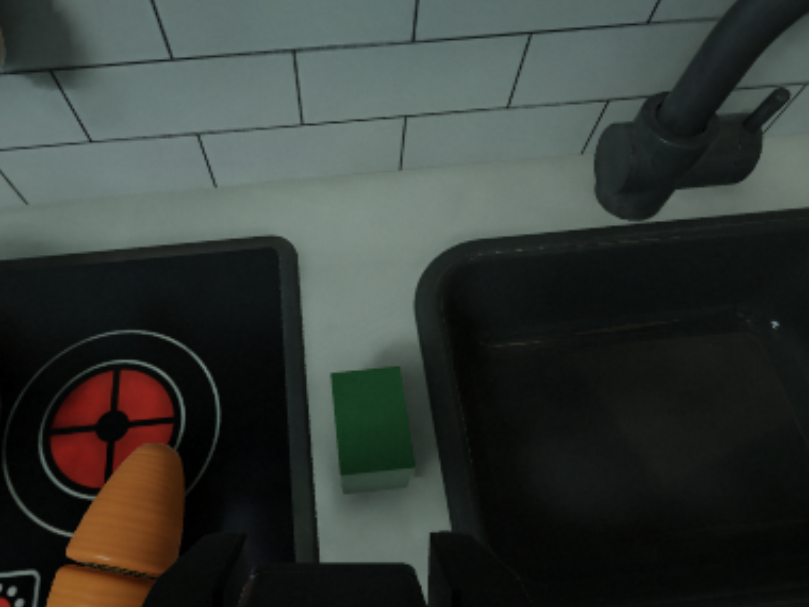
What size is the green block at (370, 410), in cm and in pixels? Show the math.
Real span ~ 4.7 cm
Edges: (366, 368), (379, 489)
Span in the image = sqrt((379 - 366)**2 + (489 - 368)**2) = 122 px
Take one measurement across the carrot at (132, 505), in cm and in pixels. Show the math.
Real span ~ 3.0 cm
Edges: (95, 498), (182, 516)
Span in the image = sqrt((182 - 95)**2 + (516 - 498)**2) = 89 px
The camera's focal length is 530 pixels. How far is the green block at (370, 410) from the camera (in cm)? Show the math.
Depth = focal length * real span / span in the image = 530 * 4.7 / 122 = 20.4 cm
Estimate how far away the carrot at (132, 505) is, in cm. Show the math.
Depth = focal length * real span / span in the image = 530 * 3.0 / 89 = 17.9 cm
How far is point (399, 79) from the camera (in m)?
0.235
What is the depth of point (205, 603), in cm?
11.3
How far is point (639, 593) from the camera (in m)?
0.214
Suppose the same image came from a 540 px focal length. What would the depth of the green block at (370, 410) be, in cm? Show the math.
Depth = focal length * real span / span in the image = 540 * 4.7 / 122 = 20.8 cm
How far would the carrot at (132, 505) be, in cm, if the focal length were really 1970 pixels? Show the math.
Depth = focal length * real span / span in the image = 1970 * 3.0 / 89 = 66.4 cm
